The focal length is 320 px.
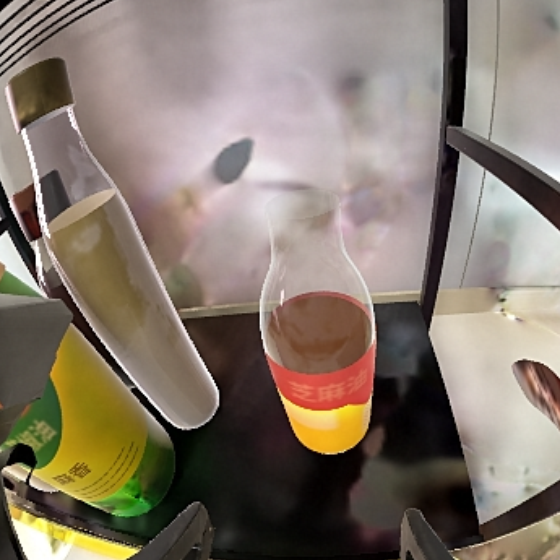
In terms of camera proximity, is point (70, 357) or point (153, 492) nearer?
point (70, 357)

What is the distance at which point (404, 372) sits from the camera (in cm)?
22.1

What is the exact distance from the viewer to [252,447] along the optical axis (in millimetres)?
196

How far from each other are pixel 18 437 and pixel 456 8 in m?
0.32

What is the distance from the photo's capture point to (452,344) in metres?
0.27

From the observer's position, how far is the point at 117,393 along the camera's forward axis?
15.1cm

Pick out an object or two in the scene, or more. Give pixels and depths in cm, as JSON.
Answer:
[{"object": "black flat panel", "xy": [276, 518], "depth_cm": 15.2}]

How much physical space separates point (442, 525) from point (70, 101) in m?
0.29

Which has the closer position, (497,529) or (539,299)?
(497,529)

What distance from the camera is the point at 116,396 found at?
14.7 centimetres

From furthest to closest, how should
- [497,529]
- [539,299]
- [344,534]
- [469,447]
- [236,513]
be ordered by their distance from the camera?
1. [539,299]
2. [469,447]
3. [236,513]
4. [344,534]
5. [497,529]

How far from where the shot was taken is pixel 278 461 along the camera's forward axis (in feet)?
0.60

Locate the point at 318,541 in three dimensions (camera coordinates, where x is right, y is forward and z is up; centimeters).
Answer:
(1.7, 13.6, -14.9)

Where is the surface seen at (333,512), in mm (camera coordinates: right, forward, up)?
(27, 150, -137)

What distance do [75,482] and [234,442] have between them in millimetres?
115

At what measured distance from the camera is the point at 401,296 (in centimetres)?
29.3

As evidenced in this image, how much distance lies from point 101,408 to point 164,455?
2.73 inches

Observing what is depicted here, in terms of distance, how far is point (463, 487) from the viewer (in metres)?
0.14
